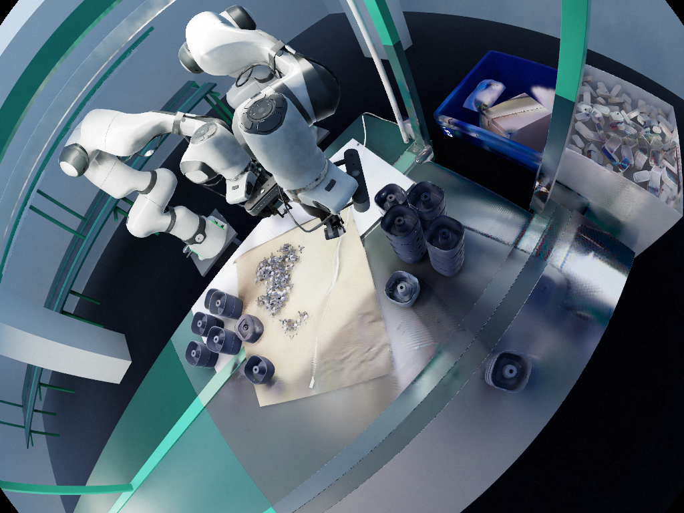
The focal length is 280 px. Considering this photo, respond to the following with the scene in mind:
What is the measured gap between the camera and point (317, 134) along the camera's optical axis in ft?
3.644

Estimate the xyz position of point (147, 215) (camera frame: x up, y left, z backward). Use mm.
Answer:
(134, 632, -771)

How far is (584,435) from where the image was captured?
0.824 m

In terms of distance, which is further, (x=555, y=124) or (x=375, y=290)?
(x=375, y=290)

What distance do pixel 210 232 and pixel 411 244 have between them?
0.759 metres

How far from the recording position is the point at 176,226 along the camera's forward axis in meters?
0.883

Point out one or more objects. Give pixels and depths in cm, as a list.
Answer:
- beige sheet [335,324]: 78.5 cm
- blue-grey housing [405,286]: 71.3 cm

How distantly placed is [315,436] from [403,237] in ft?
1.902

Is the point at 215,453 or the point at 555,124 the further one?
the point at 215,453

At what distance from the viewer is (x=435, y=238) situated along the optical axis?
2.065ft

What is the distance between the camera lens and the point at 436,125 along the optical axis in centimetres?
187.6

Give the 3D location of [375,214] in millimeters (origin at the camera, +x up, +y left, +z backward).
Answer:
(129, -104, -868)

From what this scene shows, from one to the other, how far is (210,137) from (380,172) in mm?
575

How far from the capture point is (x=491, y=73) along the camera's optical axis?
993 mm

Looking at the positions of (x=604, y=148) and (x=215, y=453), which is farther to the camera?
(x=215, y=453)

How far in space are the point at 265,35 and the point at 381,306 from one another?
0.696 m

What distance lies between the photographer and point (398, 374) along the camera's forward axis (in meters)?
0.668

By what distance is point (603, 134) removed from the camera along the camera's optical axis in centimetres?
55.8
